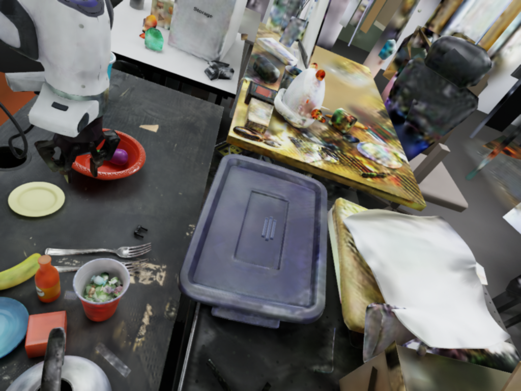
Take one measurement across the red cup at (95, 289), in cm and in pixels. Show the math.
Actual size ≈ 9.2 cm
Endpoints: (84, 311), (113, 259)
Size in pixels = √((113 − 84)² + (311 − 259)²) = 60 px
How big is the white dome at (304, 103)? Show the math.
Actual size ≈ 17.5 cm
Endpoints: (285, 119), (325, 87)
Size in pixels = √((325 − 285)² + (119 − 87)²) = 51 px
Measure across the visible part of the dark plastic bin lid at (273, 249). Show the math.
Actual size ≈ 26.1 cm
Endpoints: (195, 225), (326, 265)
Size in pixels = √((326 − 195)² + (265 − 225)²) = 137 px
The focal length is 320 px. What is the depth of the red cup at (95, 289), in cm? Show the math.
Depth = focal length × actual size / size in pixels = 320 × 9.2 / 60 = 49.1 cm
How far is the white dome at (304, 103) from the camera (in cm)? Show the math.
Depth = focal length × actual size / size in pixels = 320 × 17.5 / 51 = 109.8 cm
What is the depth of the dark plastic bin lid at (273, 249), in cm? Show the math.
Depth = focal length × actual size / size in pixels = 320 × 26.1 / 137 = 61.0 cm
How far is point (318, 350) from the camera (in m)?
0.58
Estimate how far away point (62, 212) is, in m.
0.67
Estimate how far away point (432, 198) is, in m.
1.93
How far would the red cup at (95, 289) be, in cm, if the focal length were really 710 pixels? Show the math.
Depth = focal length × actual size / size in pixels = 710 × 9.2 / 60 = 108.9 cm
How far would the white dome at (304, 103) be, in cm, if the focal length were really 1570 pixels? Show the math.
Depth = focal length × actual size / size in pixels = 1570 × 17.5 / 51 = 538.7 cm
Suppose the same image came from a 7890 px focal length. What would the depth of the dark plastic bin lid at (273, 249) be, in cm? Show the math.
Depth = focal length × actual size / size in pixels = 7890 × 26.1 / 137 = 1503.1 cm
